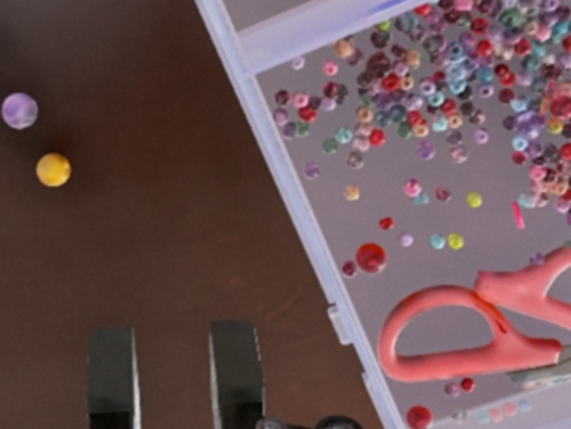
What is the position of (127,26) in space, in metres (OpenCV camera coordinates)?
(-0.029, -0.035, 0.176)

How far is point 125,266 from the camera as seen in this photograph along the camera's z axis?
204 millimetres

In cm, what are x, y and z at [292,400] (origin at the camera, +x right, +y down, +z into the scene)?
(0.1, 4.4, 23.1)

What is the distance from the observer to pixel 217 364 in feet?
0.531

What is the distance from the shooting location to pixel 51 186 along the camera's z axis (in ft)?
0.628

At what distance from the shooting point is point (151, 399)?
0.225 m

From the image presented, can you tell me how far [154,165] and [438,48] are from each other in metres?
0.059

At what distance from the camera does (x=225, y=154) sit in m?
0.193

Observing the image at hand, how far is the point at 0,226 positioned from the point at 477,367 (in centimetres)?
11.0

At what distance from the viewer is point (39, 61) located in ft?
0.580

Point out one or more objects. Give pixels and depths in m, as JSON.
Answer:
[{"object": "small pink scissors", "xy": [570, 358], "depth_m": 0.228}]

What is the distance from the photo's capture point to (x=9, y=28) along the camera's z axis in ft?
0.566

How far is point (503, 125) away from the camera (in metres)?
0.195
